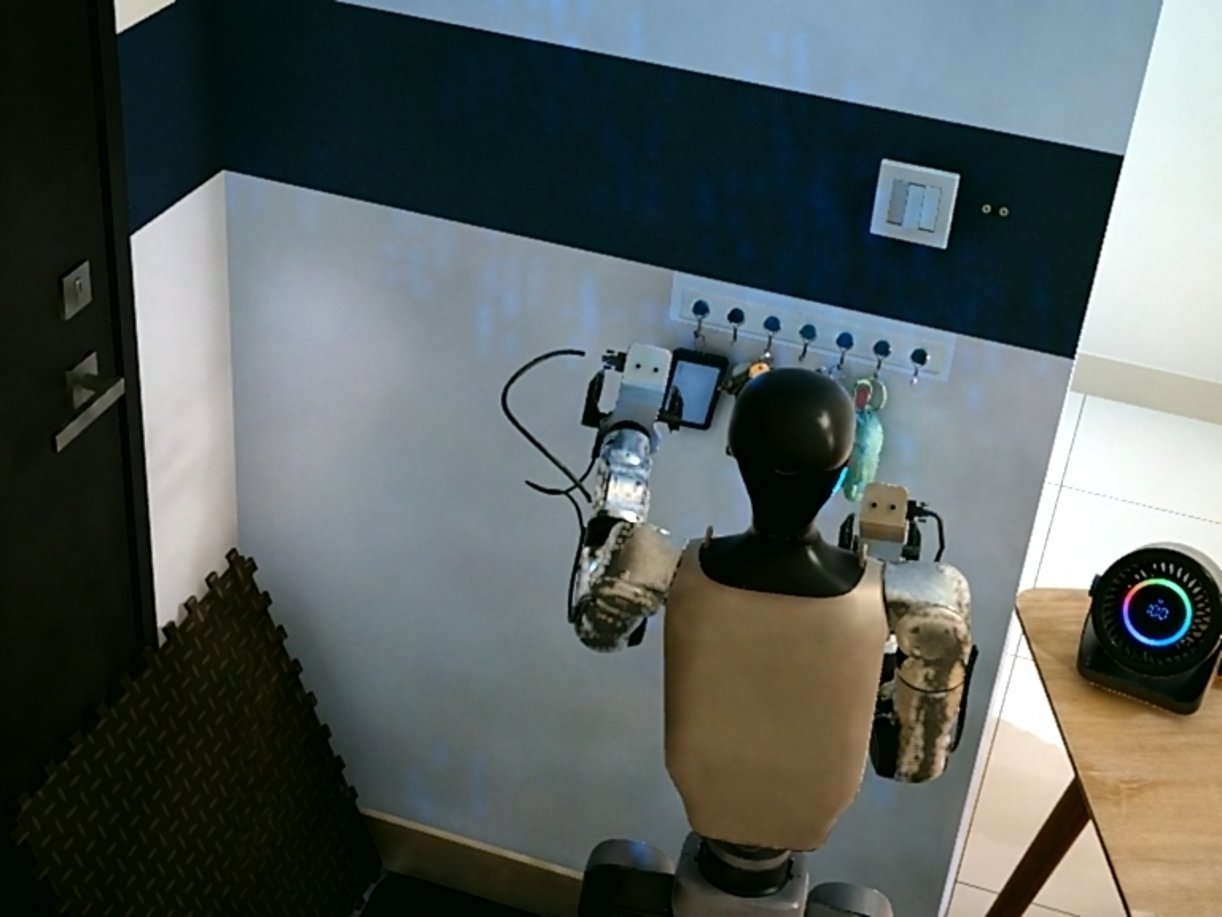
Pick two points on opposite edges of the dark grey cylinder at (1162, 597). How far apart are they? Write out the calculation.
Real span ≈ 18.4 cm
Opposite edges: (1130, 696), (1181, 542)
Span in the image = sqrt((1181 - 1130)^2 + (696 - 542)^2) = 162 px
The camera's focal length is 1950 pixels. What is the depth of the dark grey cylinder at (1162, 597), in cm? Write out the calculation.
Depth = focal length * real span / span in the image = 1950 * 18.4 / 162 = 221.5 cm
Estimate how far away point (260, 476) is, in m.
2.668
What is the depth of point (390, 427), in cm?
255.1
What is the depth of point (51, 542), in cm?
226.0
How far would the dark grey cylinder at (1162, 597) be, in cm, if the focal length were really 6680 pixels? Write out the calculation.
Depth = focal length * real span / span in the image = 6680 * 18.4 / 162 = 758.7 cm
